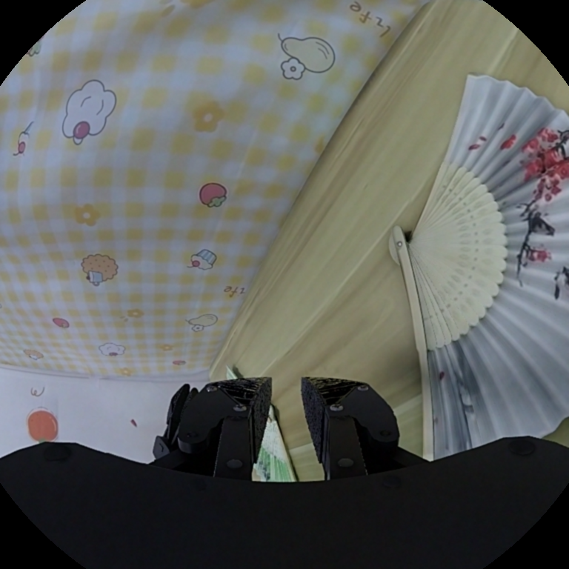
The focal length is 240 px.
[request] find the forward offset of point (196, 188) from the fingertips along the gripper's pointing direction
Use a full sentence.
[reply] Looking down the gripper's axis, the fingertips are behind point (196, 188) by 9.7cm.
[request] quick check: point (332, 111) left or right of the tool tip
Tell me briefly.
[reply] Measured against the claw, point (332, 111) lies right.
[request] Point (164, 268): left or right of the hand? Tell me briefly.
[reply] Measured against the claw, point (164, 268) lies left.
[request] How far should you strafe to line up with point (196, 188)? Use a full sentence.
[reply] Seen from the wrist camera, point (196, 188) is offset from the fingertips by 10.8cm to the left.
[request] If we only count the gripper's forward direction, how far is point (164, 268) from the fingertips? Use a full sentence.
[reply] The gripper's remaining advance to be level with point (164, 268) is 19.6cm.
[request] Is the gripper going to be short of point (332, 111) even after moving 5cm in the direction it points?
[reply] yes
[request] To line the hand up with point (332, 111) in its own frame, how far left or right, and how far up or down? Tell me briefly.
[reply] The gripper should go 6.0cm to the right and 29.6cm up.
